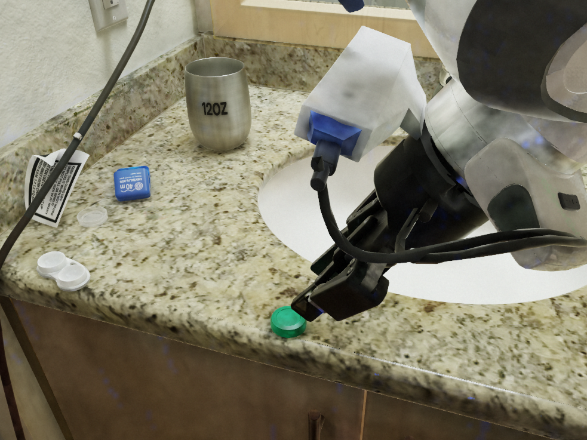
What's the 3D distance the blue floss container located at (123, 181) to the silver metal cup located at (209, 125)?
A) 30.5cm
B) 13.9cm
B
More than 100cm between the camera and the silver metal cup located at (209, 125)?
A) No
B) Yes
A
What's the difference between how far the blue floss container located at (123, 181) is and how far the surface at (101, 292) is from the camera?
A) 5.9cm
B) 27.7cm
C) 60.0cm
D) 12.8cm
D
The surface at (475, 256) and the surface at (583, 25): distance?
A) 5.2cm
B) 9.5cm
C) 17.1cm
B
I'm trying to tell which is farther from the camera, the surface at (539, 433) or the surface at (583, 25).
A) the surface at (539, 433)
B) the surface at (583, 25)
A
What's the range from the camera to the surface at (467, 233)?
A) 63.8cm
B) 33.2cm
B
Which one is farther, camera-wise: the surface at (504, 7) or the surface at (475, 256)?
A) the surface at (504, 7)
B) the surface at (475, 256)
B
